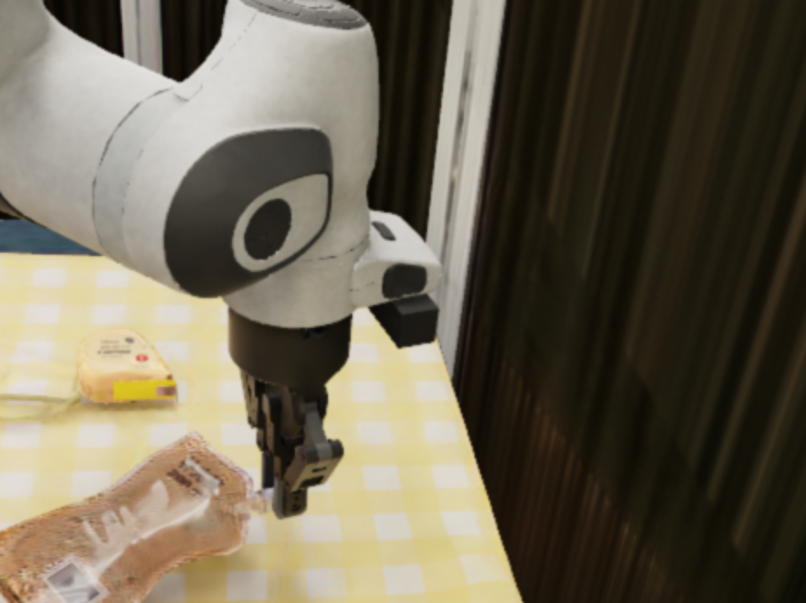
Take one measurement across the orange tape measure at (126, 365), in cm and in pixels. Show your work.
True size ≈ 6.6 cm
Edges: (76, 365), (165, 365)
Apparent size = 165 − 76 = 89 px
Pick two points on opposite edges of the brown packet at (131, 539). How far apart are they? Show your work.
True size ≈ 18.0 cm
Edges: (7, 602), (252, 479)
Apparent size = √((252 − 7)² + (602 − 479)²) = 274 px
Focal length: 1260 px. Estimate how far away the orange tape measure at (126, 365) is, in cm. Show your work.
Depth = focal length × true size ÷ apparent size = 1260 × 6.6 ÷ 89 = 93.4 cm
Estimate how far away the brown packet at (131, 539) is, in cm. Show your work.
Depth = focal length × true size ÷ apparent size = 1260 × 18.0 ÷ 274 = 82.8 cm
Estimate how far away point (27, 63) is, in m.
0.611
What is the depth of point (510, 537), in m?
1.552
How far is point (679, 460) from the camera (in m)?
1.442
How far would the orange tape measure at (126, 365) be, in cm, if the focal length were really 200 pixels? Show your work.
Depth = focal length × true size ÷ apparent size = 200 × 6.6 ÷ 89 = 14.8 cm
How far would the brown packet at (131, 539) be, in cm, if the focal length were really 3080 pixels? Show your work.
Depth = focal length × true size ÷ apparent size = 3080 × 18.0 ÷ 274 = 202.3 cm
